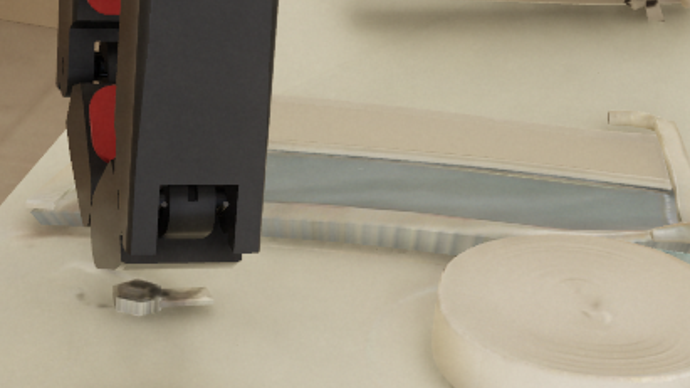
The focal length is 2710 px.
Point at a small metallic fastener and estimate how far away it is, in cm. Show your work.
Pixel: (150, 293)
Edges: (112, 297), (212, 297)
Size in the image = 212 - 112 = 100 px
Actual size: about 3.3 cm
Distance from the camera = focal length * actual size / size in the image = 2710 * 3.3 / 100 = 89.4 cm
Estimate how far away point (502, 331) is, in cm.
86.0
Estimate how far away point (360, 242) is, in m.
0.962
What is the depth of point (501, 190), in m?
1.006
